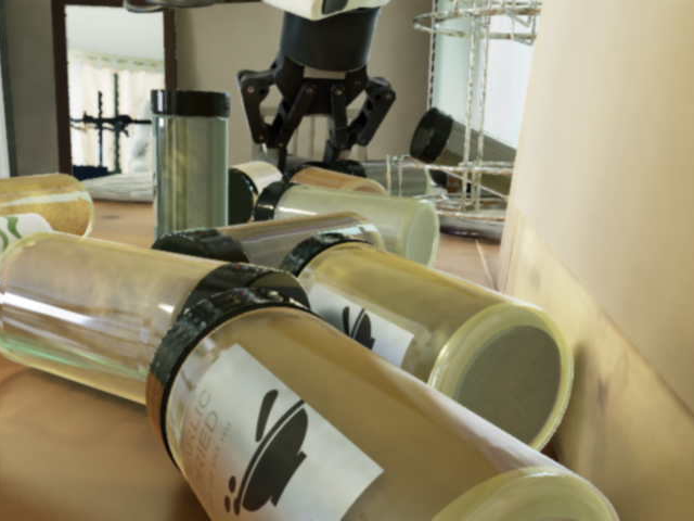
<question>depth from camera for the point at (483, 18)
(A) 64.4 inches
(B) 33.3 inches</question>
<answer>(A)</answer>
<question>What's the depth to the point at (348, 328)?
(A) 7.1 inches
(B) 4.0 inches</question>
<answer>(A)</answer>
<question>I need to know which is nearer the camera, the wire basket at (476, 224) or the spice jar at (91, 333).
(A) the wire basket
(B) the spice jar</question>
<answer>(B)</answer>
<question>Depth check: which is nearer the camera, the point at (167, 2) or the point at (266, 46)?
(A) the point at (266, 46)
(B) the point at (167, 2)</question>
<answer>(B)</answer>
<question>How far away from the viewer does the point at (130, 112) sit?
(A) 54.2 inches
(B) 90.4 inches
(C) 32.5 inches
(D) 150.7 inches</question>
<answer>(B)</answer>
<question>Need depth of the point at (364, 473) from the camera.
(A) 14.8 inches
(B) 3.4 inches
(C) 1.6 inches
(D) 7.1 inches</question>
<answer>(B)</answer>
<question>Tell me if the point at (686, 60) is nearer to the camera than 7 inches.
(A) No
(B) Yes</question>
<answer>(B)</answer>
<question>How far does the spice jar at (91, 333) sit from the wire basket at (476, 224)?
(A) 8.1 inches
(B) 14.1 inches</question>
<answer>(B)</answer>
